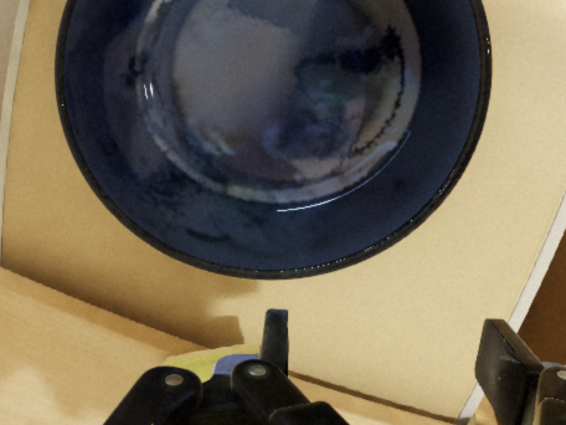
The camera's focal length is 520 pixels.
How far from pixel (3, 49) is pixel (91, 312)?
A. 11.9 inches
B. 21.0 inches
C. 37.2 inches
A.
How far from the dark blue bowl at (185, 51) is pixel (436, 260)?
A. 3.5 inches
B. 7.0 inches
B.
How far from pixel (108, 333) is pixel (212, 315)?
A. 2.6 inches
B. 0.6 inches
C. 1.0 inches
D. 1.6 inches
A.
